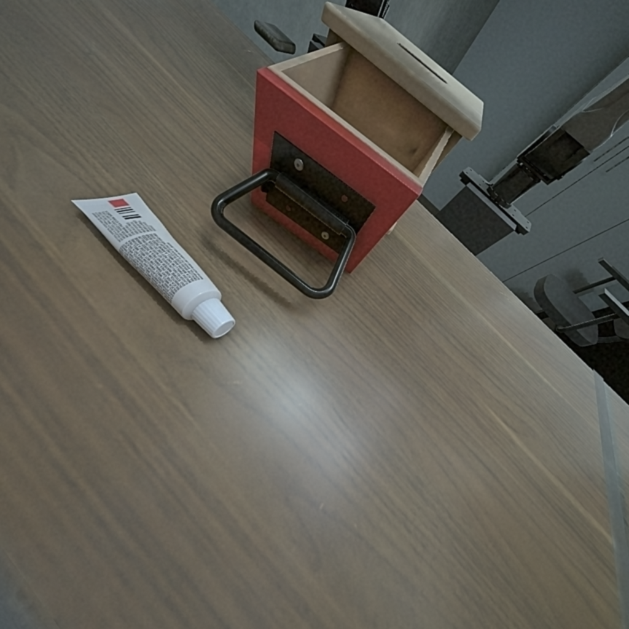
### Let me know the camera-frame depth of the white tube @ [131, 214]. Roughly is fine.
13 cm

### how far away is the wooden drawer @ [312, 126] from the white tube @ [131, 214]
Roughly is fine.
13 cm

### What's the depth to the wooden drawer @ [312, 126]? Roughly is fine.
12 cm

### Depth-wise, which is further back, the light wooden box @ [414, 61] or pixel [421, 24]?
pixel [421, 24]

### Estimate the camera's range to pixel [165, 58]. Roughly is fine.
24 cm

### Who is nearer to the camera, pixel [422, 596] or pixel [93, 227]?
pixel [422, 596]

